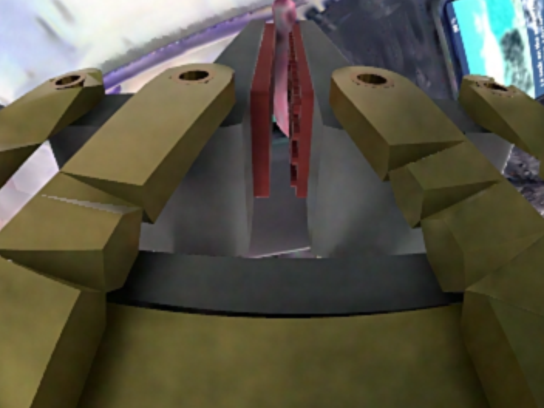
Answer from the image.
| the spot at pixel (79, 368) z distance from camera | 1.6cm. |
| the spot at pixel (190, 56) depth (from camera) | 12.6cm. |
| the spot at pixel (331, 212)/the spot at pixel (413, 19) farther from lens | The spot at pixel (413, 19). |
